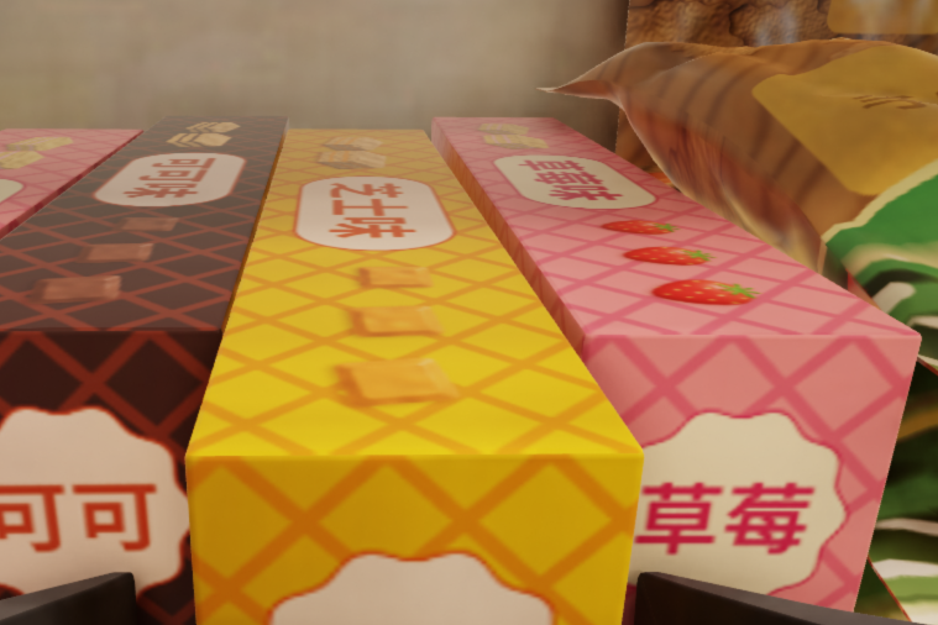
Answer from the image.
Question: to point at the spot at pixel (x=833, y=183) how must the gripper move in left right and up down
Answer: Needs 0.076 m to the right and 0.054 m up to point at the spot at pixel (x=833, y=183).

Question: the spot at pixel (x=937, y=73) relative to the jaws, all three axes please
Answer: Travel 0.107 m to the right, 0.073 m up and 0.071 m forward.

Question: how far left-right is the spot at pixel (x=6, y=284) relative to the hand
Answer: My estimate is 0.050 m to the left.

